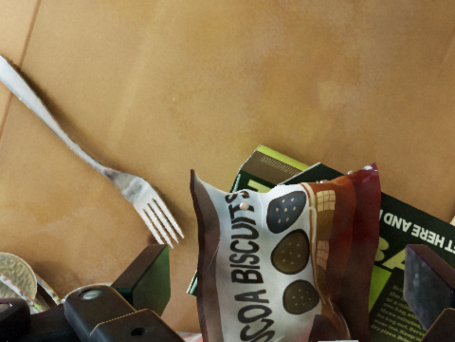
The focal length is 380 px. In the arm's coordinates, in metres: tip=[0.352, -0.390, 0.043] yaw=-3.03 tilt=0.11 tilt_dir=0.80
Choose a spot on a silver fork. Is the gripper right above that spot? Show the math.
Silver fork: pixel (17, 84)
Going straight down, the gripper lands at: (290, 232)
Error right in the image ≈ -0.184 m
Error up in the image ≈ 0.070 m
Image right, in the arm's axes = (cos(yaw), sin(yaw)) = (cos(-3.03), sin(-3.03)) = (-0.994, -0.111)
Image up, in the arm's axes = (-sin(yaw), cos(yaw)) = (0.111, -0.994)
Move = error right * image right + error up * image up = -0.184 * (-0.994, -0.111) + 0.070 * (0.111, -0.994) = (0.191, -0.049) m
Target = tip + move = (0.352, -0.390) + (0.191, -0.049) = (0.543, -0.439) m
Distance to move = sqrt(0.191^2 + (-0.049)^2) = 0.197 m
Lined up (within 0.02 m)? 0.197 >= 0.02, so no
